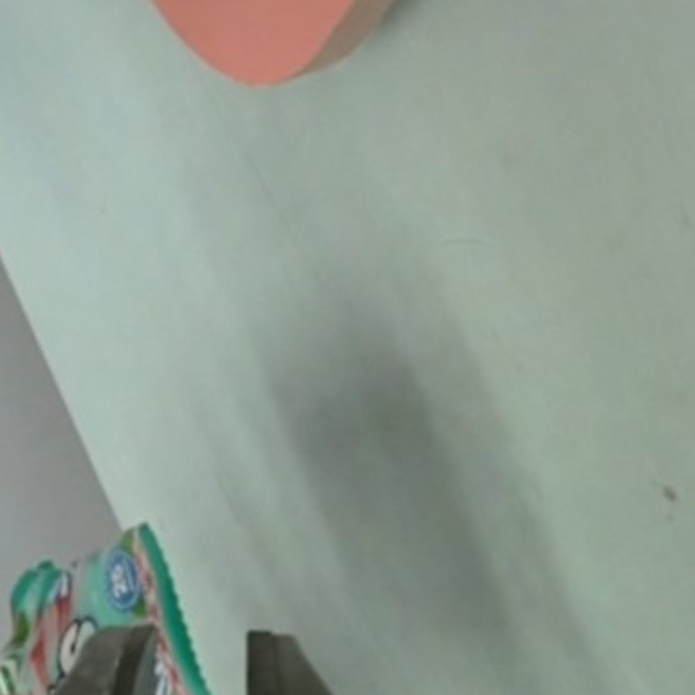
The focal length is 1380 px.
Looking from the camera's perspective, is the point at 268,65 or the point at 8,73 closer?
the point at 268,65

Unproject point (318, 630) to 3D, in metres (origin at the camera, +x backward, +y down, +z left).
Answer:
(-0.592, 0.122, 0.013)

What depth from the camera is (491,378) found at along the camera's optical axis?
0.381m

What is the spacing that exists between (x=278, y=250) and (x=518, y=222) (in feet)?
0.502

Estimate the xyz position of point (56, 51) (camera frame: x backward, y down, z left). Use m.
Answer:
(-0.622, -0.134, 0.132)

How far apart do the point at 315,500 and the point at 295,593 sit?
0.263 feet

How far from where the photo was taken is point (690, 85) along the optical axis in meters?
0.272

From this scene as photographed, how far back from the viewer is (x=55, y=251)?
759 millimetres

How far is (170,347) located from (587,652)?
0.976 feet

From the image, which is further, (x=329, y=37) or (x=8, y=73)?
(x=8, y=73)

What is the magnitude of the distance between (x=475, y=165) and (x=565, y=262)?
0.037m

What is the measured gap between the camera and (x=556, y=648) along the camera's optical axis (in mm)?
405

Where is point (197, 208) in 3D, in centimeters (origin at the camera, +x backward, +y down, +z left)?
(-53.5, -5.4, 5.8)

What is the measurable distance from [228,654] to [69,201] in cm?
25.6

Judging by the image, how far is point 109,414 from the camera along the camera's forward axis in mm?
785

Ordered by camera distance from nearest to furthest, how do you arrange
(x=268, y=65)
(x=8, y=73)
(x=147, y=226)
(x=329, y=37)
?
(x=329, y=37) → (x=268, y=65) → (x=147, y=226) → (x=8, y=73)

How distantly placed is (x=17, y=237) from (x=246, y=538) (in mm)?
291

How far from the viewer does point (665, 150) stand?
28.5cm

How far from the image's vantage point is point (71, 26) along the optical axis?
591 millimetres

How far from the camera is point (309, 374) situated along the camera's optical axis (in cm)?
49.6

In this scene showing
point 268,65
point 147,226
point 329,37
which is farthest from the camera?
point 147,226

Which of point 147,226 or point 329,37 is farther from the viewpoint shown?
point 147,226

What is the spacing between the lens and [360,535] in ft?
1.671
